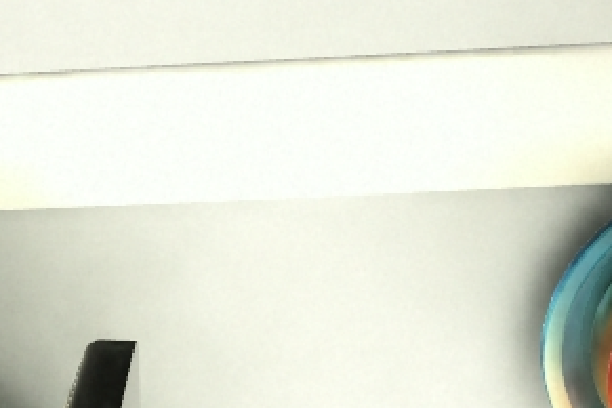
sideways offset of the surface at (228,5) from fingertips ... Left: 3.3cm
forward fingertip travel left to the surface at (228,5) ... 12.3cm
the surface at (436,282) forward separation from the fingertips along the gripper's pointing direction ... 12.9cm
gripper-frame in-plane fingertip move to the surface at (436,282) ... Right: 2.2cm / down: 3.5cm
